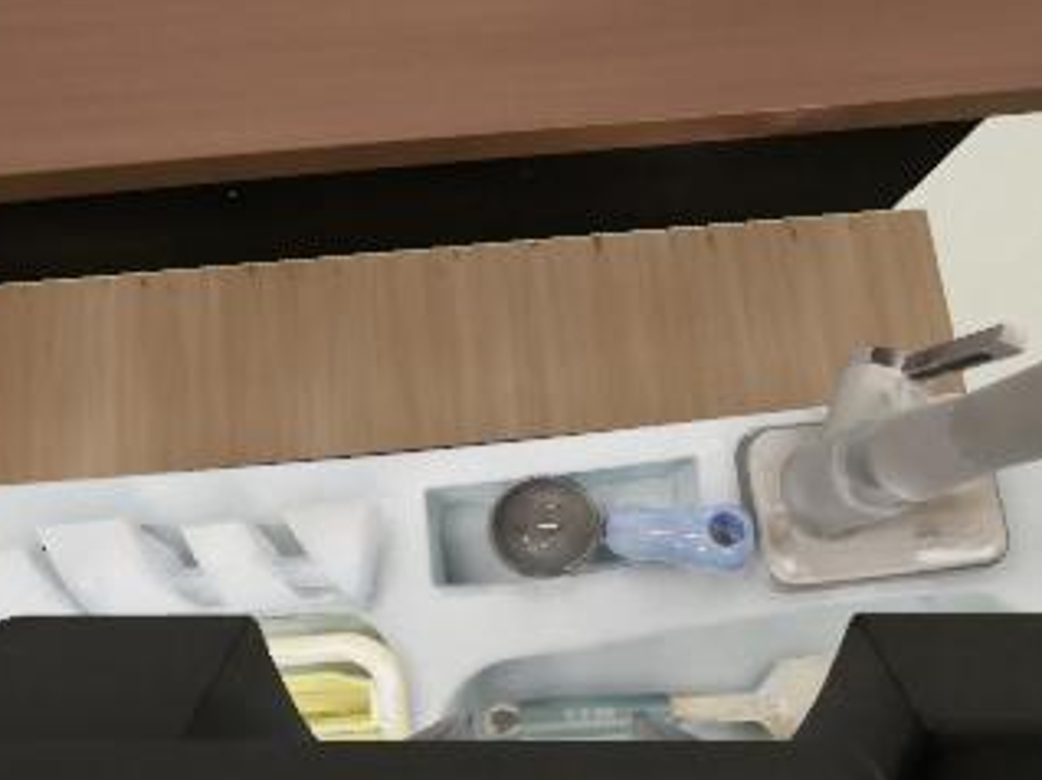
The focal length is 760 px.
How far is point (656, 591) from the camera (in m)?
0.253
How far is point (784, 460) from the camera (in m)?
0.255
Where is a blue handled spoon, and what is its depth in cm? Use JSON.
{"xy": [545, 539], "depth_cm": 26.6}
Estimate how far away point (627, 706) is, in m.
0.286
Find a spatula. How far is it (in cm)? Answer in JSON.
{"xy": [781, 706], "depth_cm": 29.8}
